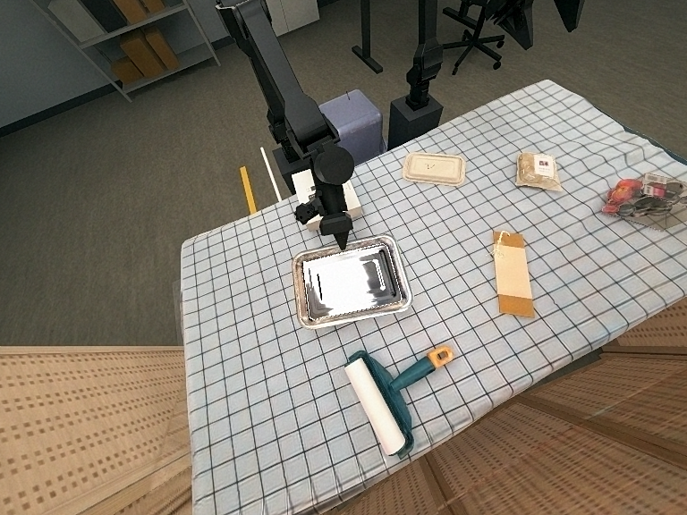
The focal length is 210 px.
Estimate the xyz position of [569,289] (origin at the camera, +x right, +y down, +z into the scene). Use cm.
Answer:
(50.9, 7.2, 46.8)

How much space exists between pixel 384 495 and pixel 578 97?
5.132 ft

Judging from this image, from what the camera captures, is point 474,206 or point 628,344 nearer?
point 474,206

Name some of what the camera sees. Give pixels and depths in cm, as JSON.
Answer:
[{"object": "beige strip", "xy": [520, 305], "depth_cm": 46.5}, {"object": "metal tray", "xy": [373, 274], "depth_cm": 48.0}, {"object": "lint roller", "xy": [383, 410], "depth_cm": 39.1}, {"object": "packaged snack", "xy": [541, 176], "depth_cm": 56.1}, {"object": "beige paper container lid", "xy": [425, 173], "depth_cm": 63.7}]

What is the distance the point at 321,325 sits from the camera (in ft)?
1.439

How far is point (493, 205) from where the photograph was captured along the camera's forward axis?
0.576 m

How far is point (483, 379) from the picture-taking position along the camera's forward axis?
0.424m

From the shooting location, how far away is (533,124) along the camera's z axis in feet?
2.199

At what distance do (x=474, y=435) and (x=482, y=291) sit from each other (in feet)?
2.470

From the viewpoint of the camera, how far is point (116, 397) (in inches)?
25.01

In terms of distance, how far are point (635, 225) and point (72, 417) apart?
1470mm

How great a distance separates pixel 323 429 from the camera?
0.426 m

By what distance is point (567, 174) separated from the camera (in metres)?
0.582

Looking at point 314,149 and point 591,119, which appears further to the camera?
point 591,119

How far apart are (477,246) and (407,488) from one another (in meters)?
0.920

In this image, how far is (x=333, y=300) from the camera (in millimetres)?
469

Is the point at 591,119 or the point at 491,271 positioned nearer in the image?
the point at 491,271

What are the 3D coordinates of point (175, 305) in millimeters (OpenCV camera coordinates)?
(-1141, 325, 1414)
